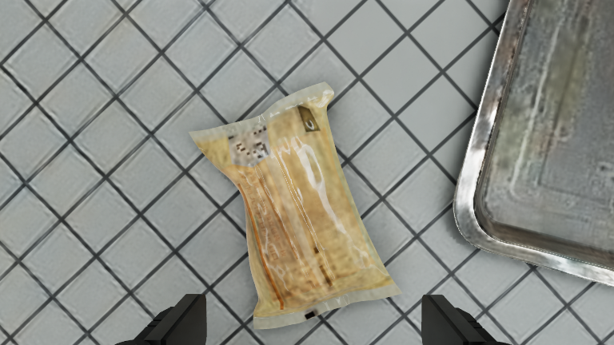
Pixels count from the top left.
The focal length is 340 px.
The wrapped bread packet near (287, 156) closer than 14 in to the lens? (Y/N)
Y.
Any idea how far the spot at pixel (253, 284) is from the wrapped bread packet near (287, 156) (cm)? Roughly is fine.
11 cm.
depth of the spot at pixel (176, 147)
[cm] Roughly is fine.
26 cm.
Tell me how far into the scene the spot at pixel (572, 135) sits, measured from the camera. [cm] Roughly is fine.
25 cm.
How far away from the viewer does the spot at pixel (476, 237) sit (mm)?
238 mm.
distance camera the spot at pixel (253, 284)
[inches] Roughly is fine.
10 in.
